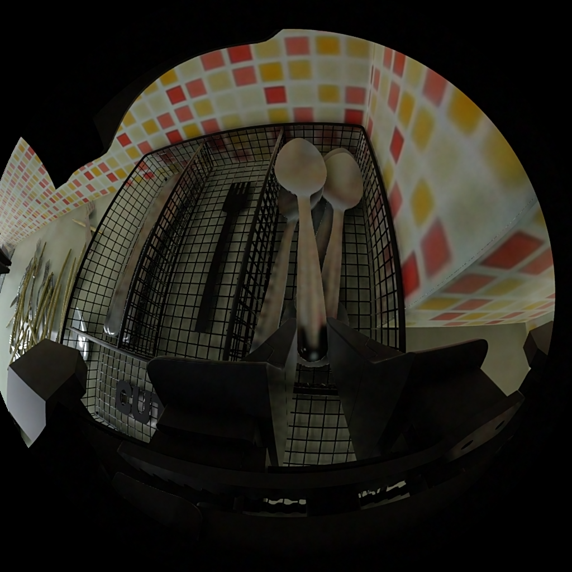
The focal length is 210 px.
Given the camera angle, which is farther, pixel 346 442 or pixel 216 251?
pixel 216 251

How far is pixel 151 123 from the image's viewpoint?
0.505ft

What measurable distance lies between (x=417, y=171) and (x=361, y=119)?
139mm

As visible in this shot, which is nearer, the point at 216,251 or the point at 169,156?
the point at 216,251

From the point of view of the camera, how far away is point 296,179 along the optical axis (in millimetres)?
153

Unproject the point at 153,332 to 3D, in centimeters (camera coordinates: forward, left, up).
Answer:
(15.1, 11.2, -4.0)

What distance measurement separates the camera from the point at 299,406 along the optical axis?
0.122 metres

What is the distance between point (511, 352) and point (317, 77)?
1.004ft

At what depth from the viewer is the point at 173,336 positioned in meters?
0.148

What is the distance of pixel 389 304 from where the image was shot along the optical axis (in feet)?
0.377

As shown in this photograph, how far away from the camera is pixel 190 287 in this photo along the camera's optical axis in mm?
162

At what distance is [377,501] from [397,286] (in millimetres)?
92

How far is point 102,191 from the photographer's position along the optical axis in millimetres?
244

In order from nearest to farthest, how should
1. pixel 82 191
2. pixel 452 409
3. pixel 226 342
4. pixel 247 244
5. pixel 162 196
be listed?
1. pixel 452 409
2. pixel 226 342
3. pixel 247 244
4. pixel 162 196
5. pixel 82 191

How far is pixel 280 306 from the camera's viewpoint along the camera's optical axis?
11.8 cm

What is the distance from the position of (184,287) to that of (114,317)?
0.257ft

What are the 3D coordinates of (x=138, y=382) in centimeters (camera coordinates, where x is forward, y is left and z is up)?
(13.5, 12.6, -8.2)
